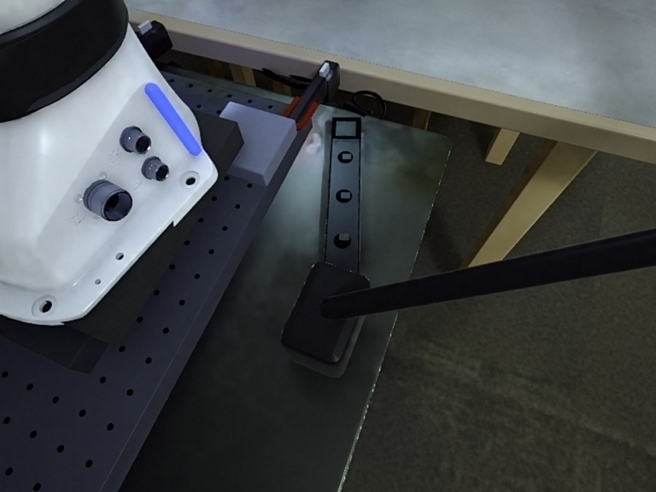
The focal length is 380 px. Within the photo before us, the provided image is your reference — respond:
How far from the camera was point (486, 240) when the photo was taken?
2.680 feet

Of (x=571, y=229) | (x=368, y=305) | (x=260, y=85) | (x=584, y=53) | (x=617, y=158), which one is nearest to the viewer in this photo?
(x=368, y=305)

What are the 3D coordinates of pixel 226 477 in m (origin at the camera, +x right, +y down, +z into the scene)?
(-0.075, 0.171, 0.283)

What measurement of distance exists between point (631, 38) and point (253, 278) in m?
0.504

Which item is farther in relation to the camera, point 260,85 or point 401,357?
point 260,85

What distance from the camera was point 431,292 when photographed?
0.722 ft

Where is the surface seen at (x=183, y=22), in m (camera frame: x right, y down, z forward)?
(-0.184, -0.284, 0.488)

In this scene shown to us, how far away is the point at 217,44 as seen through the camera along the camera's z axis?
1.561 ft

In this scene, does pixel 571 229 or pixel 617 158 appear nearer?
pixel 571 229

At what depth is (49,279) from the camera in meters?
0.253

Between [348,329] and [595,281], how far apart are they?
3.693ft

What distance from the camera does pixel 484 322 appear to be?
1.058m

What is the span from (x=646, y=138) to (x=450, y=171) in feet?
3.040

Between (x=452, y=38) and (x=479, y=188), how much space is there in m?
0.875

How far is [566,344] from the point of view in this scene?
3.355 feet

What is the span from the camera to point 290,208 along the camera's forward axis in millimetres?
385

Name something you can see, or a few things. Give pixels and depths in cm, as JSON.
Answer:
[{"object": "dark flat bar", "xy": [343, 225], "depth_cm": 35.3}]

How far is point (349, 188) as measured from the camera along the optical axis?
372 mm
